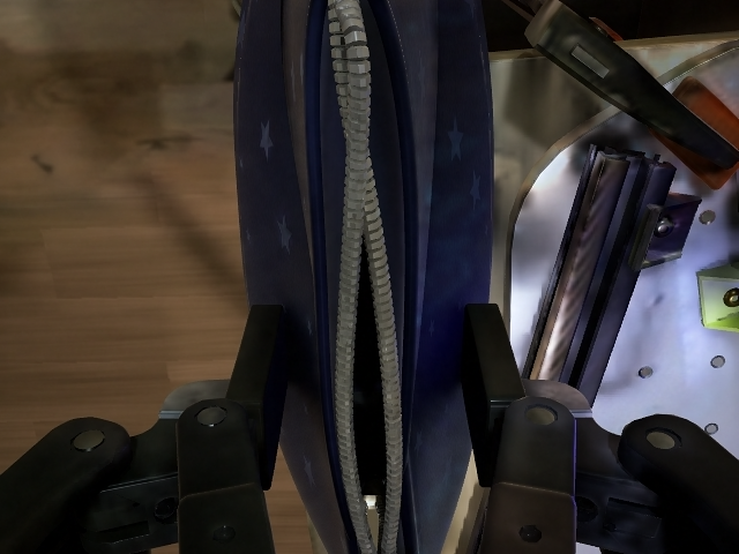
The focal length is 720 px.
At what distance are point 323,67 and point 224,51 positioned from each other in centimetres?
99.4

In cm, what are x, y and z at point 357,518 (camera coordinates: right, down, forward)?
(-0.2, 4.1, 12.3)

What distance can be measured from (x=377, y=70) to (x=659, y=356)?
0.297 metres

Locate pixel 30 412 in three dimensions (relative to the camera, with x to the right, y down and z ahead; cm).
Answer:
(-61.4, 24.6, 131.1)

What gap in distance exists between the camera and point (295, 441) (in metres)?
0.177

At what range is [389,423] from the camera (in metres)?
0.114

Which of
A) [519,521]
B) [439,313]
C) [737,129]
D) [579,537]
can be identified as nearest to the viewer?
[519,521]

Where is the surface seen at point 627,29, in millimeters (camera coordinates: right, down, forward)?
(358, -344, 1005)

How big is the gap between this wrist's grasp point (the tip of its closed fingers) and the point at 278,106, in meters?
0.057

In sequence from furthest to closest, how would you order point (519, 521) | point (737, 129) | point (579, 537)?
1. point (737, 129)
2. point (579, 537)
3. point (519, 521)

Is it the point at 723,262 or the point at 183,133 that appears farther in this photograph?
the point at 183,133

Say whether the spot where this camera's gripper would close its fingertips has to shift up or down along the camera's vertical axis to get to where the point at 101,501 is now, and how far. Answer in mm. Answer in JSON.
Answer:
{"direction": "down", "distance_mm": 21}

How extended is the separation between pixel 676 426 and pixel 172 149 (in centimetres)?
105.5

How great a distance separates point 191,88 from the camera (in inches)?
41.28

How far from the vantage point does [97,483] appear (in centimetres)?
11.0

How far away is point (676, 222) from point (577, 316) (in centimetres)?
5.9

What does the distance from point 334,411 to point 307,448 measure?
53mm

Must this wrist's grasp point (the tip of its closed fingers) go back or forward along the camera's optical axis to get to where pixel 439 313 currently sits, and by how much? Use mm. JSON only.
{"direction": "back", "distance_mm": 23}

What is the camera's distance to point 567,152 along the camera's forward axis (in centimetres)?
30.5

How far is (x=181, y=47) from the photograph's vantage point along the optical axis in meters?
1.023

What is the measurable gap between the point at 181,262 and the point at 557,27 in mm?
995

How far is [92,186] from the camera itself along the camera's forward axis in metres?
1.117

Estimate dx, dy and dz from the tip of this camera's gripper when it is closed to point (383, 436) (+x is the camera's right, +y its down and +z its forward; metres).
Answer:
(0.004, 0.045, 0.099)

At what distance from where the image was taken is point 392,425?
114 mm

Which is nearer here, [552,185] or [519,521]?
[519,521]

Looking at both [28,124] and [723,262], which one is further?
[28,124]

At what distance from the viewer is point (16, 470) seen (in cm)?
10.9
